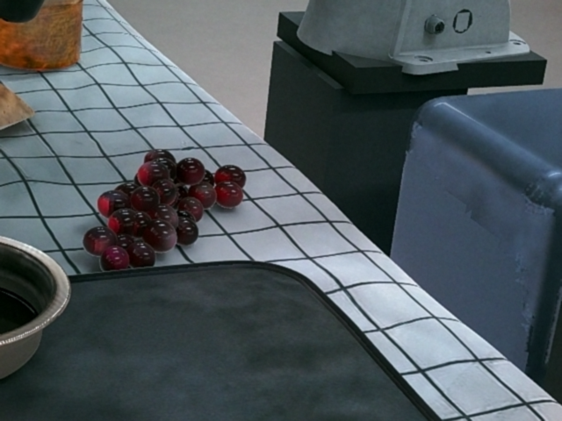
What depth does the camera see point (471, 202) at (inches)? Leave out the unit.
41.3
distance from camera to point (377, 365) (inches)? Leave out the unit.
28.5
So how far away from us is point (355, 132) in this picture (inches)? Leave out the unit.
47.4
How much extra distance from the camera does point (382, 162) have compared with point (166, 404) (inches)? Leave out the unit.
22.2
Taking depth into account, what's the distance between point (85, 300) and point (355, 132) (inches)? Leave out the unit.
19.6
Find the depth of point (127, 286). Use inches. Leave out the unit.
30.6
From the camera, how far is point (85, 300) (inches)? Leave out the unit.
29.8
